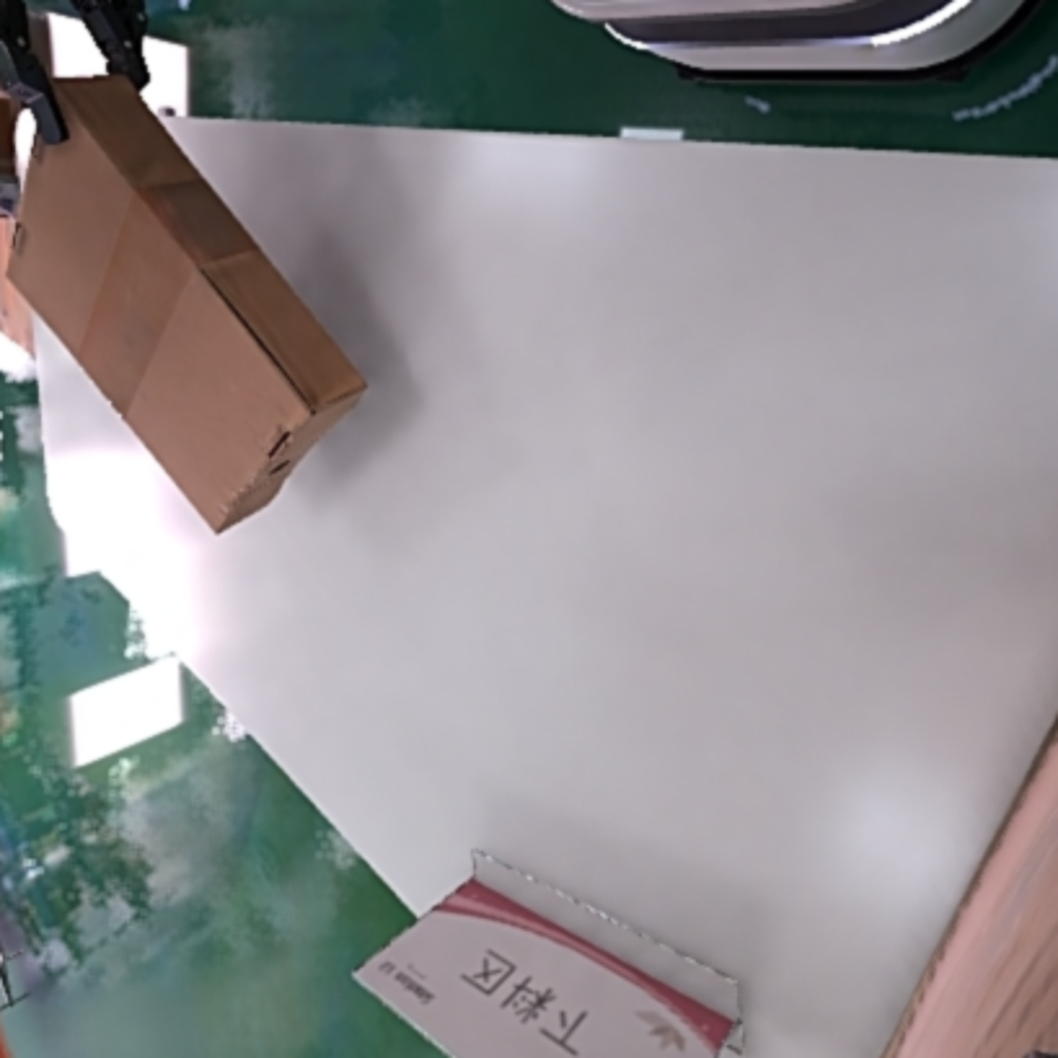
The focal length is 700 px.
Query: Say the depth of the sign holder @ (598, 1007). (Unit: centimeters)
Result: Roughly 39 centimeters
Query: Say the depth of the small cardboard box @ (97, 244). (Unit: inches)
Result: Roughly 17 inches
